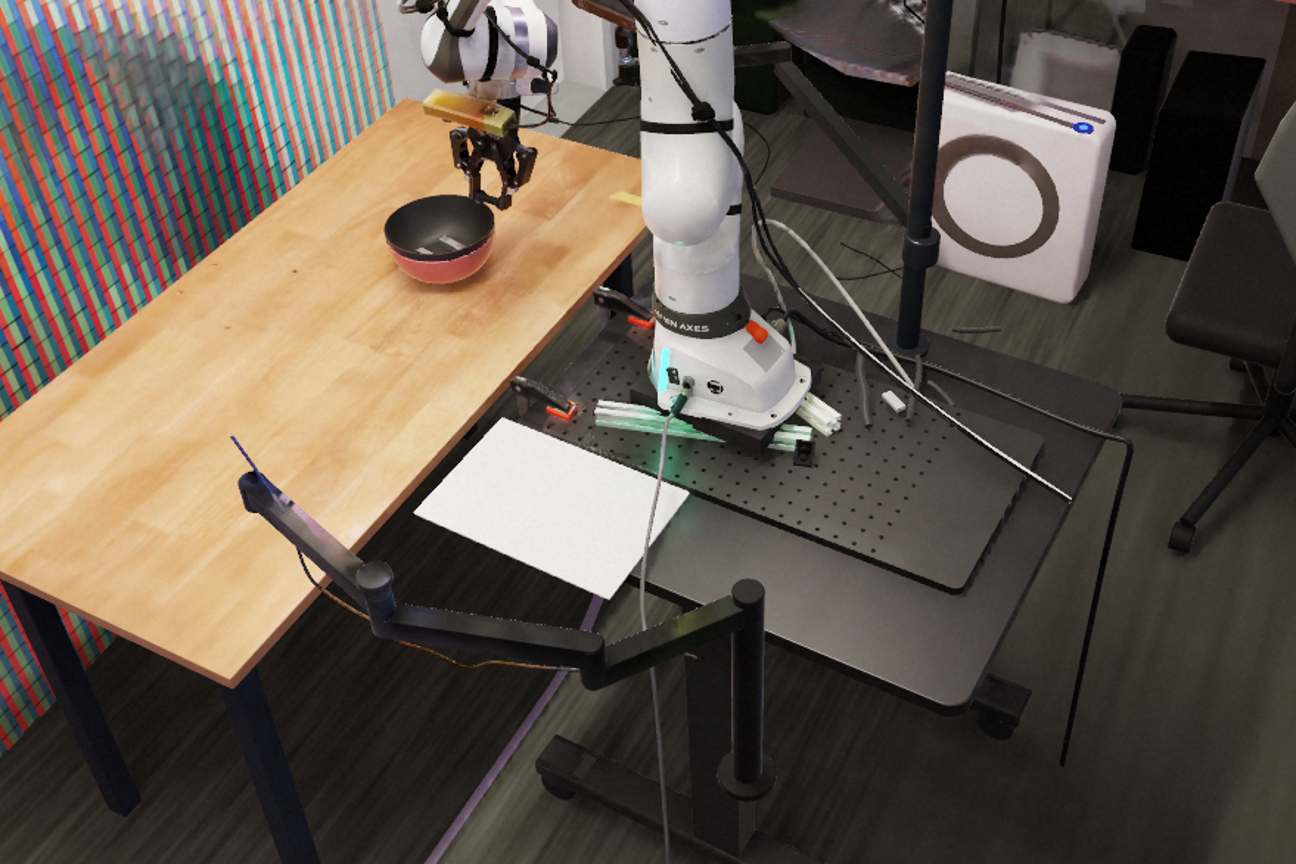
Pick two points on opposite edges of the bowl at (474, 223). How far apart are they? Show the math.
True size ≈ 16.9 cm
Edges: (383, 228), (493, 228)
Size in the image = 493 − 383 = 110 px
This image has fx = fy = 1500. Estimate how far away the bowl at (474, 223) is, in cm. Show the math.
Depth = focal length × true size / size in the image = 1500 × 16.9 / 110 = 230.5 cm
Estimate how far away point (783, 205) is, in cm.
375.1
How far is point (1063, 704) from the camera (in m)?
2.571
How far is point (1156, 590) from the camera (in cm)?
275.4
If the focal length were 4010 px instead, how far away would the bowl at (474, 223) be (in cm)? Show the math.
Depth = focal length × true size / size in the image = 4010 × 16.9 / 110 = 616.1 cm
